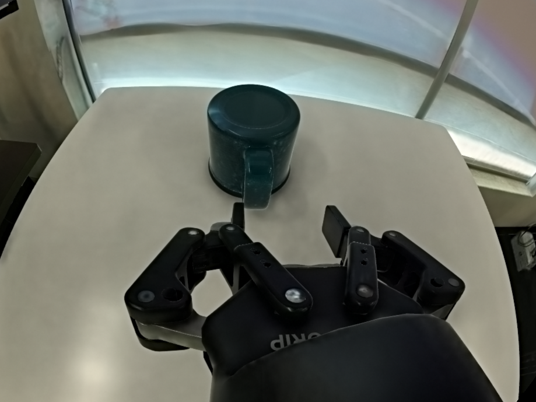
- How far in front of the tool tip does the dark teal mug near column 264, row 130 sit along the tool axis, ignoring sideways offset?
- 5.5cm
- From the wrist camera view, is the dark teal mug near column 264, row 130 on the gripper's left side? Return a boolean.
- true
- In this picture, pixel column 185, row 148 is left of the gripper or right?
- left
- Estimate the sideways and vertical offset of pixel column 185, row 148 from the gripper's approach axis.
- left 11.1cm; up 2.2cm
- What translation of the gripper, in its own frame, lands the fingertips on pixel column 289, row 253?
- right 1.7cm; down 6.8cm; forward 4.8cm
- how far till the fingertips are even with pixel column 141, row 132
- 18.9cm
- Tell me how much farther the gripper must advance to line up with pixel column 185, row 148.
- 16.3cm
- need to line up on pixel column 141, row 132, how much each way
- left 18.7cm; up 4.5cm
